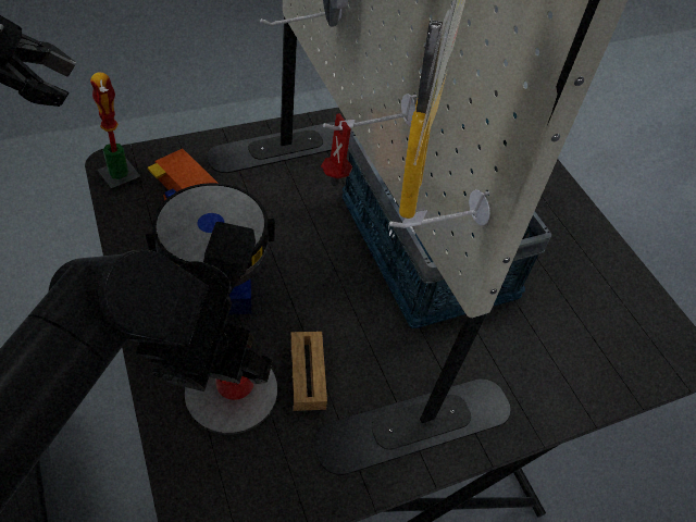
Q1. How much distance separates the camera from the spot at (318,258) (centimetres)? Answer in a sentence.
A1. The camera is 106.9 centimetres from the spot at (318,258).

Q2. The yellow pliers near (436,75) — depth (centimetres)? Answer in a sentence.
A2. The camera is 42.1 centimetres from the yellow pliers near (436,75).

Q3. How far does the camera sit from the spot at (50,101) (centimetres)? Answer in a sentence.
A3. The spot at (50,101) sits about 95.9 centimetres away.

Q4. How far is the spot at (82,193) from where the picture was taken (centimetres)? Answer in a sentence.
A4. That's 203.0 centimetres.

